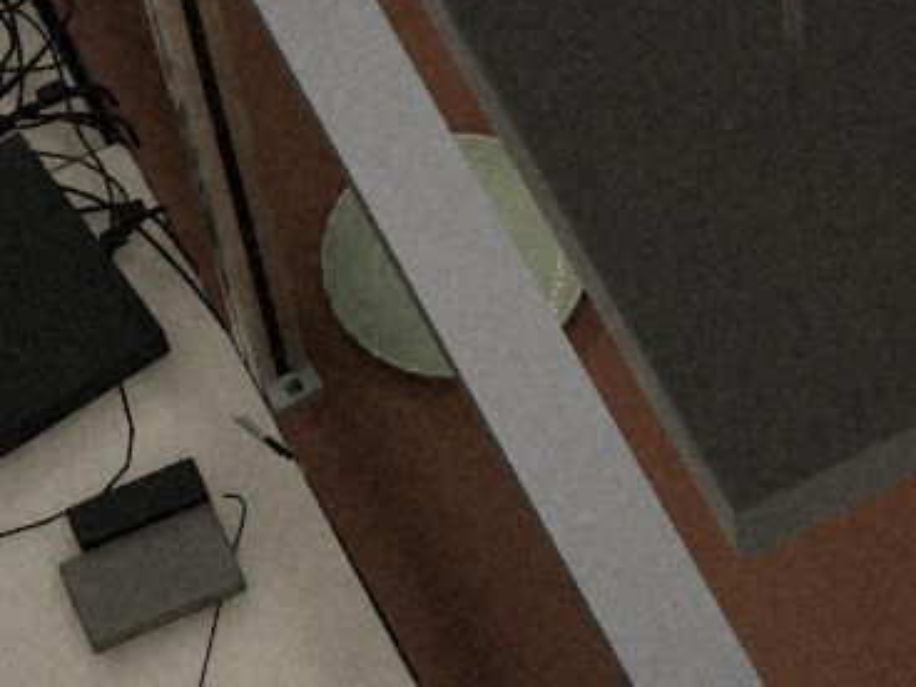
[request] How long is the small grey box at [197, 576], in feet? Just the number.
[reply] 0.4
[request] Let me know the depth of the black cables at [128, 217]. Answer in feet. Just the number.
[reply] 14.4
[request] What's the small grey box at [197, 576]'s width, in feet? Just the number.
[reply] 0.2
